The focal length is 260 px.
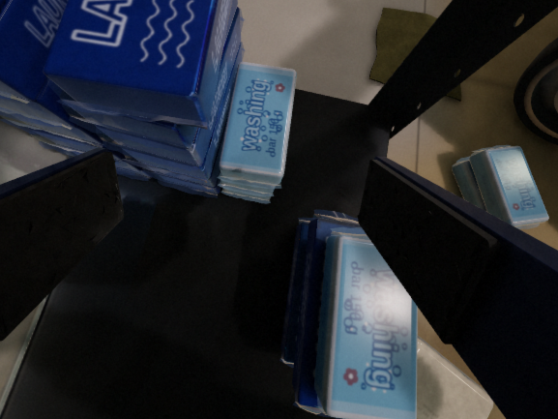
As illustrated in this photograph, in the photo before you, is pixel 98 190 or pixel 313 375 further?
pixel 313 375

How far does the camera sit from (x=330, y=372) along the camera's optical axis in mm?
152

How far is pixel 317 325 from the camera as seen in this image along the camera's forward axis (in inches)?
7.16

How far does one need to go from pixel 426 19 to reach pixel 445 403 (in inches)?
20.60

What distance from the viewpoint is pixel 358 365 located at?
15.3 centimetres

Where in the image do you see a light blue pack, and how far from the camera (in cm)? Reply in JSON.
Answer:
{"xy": [251, 107], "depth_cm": 19.7}

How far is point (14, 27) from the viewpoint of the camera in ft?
0.31

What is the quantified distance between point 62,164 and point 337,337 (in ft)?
0.49

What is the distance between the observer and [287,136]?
0.20 m

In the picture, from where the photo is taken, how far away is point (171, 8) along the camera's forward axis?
3.84 inches

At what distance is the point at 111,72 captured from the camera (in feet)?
0.30

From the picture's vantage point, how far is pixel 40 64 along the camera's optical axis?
11.0 cm

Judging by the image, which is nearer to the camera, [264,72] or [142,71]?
[142,71]

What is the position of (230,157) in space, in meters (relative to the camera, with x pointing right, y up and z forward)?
(-0.038, 0.041, 0.190)

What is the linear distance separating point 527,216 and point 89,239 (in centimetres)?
42.9

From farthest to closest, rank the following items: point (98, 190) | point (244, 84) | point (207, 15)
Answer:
point (244, 84) → point (207, 15) → point (98, 190)

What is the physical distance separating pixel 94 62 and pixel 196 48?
0.04 meters

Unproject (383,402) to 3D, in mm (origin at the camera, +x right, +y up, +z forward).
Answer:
(54, -100, 153)
